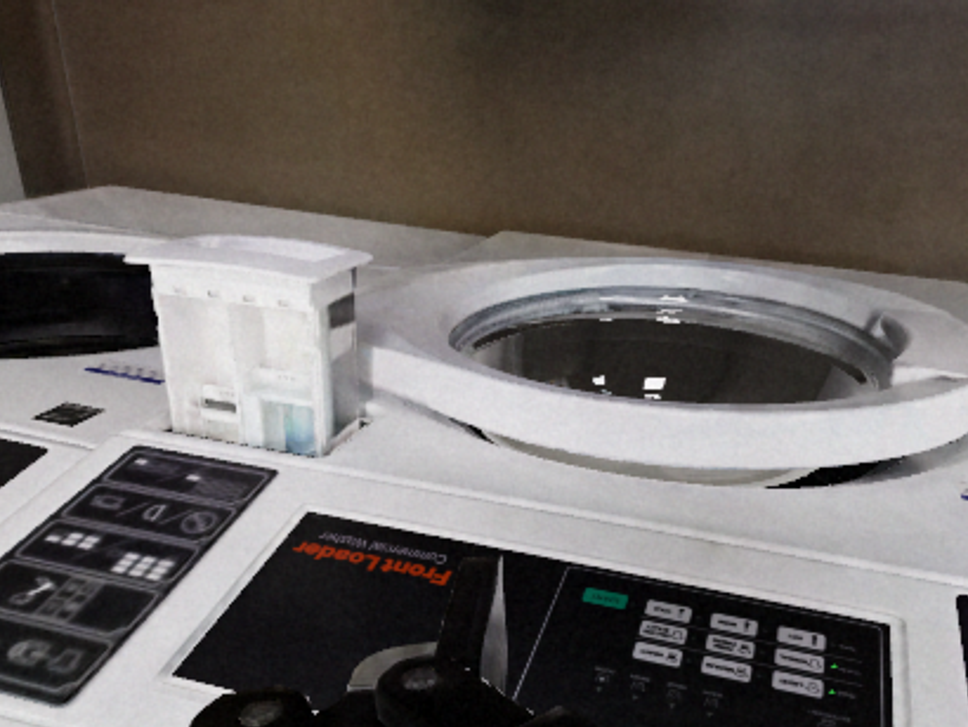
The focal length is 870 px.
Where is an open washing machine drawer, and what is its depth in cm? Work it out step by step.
Location: (286, 329)
Endpoints: (158, 335), (356, 352)
Size in pixels = sqrt((356 - 158)^2 + (352 - 335)^2) = 199 px
Actual size: about 13.1 cm
Depth = focal length * actual size / size in pixels = 870 * 13.1 / 199 = 57.3 cm
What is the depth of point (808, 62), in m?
1.178
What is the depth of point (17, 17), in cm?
137.0
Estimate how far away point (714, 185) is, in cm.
127.4
